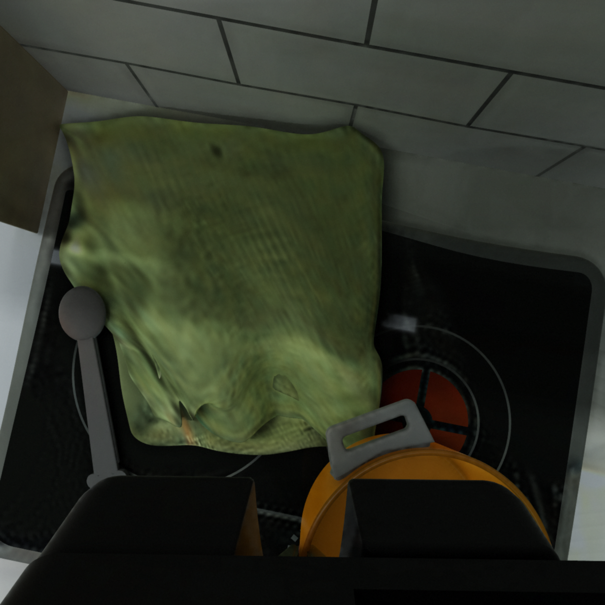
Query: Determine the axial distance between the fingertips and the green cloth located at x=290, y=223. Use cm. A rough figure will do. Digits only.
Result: 8
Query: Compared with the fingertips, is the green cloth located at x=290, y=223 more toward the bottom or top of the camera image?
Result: Top
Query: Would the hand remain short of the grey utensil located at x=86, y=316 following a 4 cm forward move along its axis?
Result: Yes
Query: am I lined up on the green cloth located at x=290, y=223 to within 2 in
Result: No
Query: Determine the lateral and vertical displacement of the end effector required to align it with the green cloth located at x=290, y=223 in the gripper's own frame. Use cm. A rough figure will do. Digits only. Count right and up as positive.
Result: (-1, 11)
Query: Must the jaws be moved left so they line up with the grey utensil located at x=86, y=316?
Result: Yes
